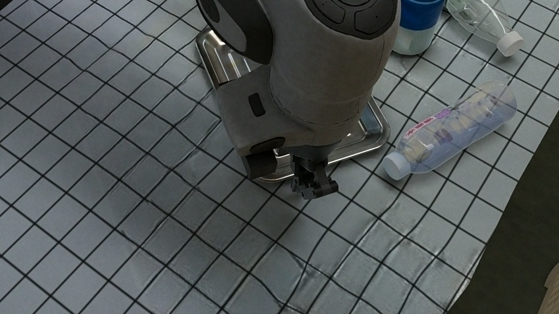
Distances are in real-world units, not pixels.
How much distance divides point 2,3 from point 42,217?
0.500 m

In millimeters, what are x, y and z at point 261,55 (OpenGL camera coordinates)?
(-14, 79, -503)

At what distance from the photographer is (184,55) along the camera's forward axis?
2.849 ft

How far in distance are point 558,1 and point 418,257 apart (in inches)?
18.57

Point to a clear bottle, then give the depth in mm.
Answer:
[491,111], 772 mm

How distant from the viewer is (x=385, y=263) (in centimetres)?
72.3

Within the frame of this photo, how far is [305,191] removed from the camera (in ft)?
2.215

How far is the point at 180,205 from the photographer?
0.752 metres

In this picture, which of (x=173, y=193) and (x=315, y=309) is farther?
(x=173, y=193)

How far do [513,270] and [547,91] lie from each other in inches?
29.52

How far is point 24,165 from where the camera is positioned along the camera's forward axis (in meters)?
0.773

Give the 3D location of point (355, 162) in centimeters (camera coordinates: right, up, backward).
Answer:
(9.2, -0.6, -79.0)

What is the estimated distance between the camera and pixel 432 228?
746 millimetres

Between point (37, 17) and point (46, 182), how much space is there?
267mm

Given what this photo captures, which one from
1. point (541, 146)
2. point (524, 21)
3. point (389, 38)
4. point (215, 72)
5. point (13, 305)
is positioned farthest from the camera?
point (541, 146)

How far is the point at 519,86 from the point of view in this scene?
0.858m

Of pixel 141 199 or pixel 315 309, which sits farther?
pixel 141 199

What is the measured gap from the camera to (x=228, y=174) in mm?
776
